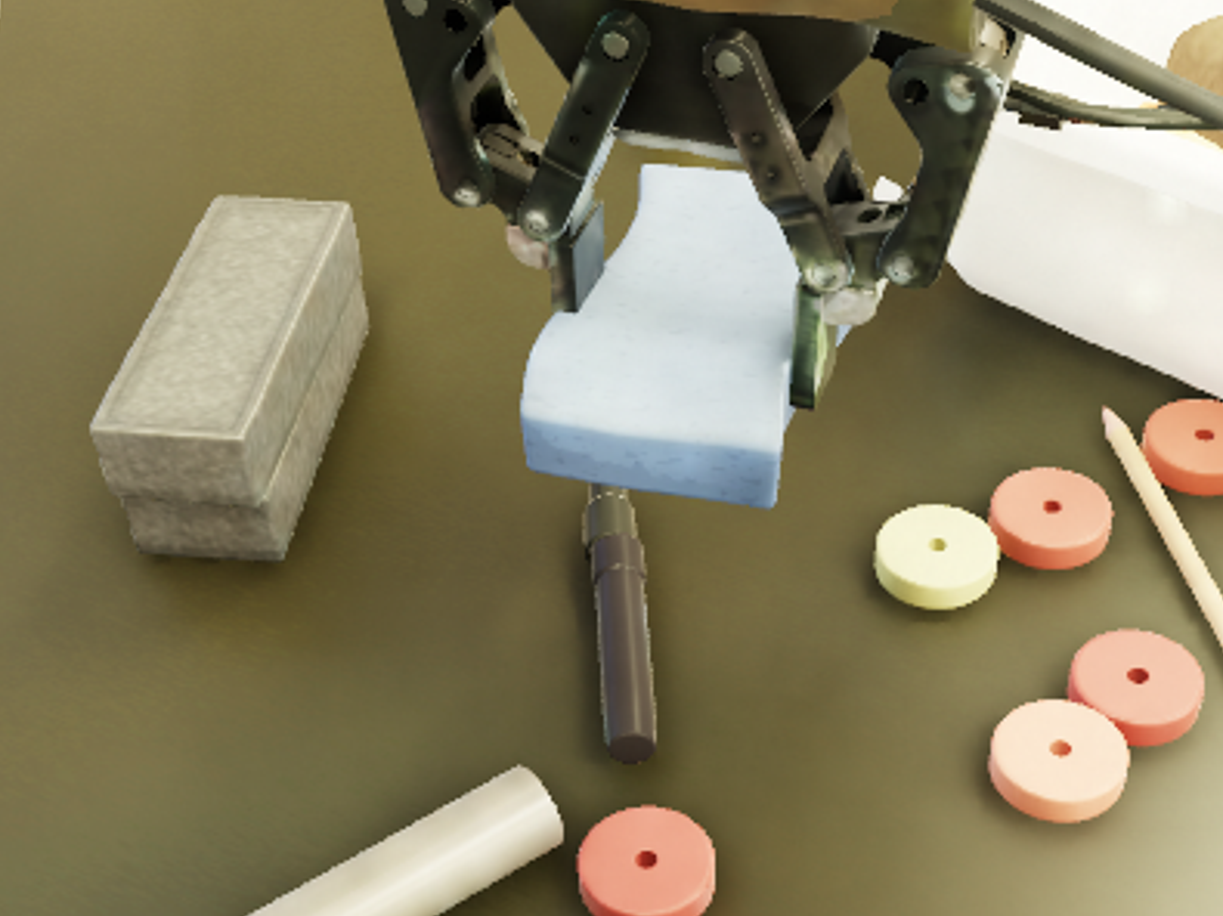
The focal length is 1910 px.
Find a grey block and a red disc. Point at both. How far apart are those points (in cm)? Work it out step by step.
Grey block: pixel (215, 400), depth ~ 58.6 cm
Red disc: pixel (1072, 512), depth ~ 59.2 cm
Gap in the image plane ~ 26.7 cm
Depth gap = 59.2 - 58.6 = 0.6 cm
Total distance = sqrt(gap in the image plane**2 + depth gap**2) = sqrt(26.7**2 + 0.6**2) = 26.7 cm
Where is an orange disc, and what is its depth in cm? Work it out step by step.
Location: (1063, 765)
Edges: (990, 747), (1126, 775)
Size in the image = sqrt((1126 - 990)**2 + (775 - 747)**2) = 139 px
Real size ~ 3.7 cm
Depth = focal length * real size / size in the image = 1910 * 3.7 / 139 = 50.8 cm
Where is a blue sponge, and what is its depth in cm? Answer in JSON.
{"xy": [685, 366], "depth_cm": 46.7}
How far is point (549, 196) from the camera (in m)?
0.454
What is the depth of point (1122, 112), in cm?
41.2
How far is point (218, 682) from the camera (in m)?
0.585
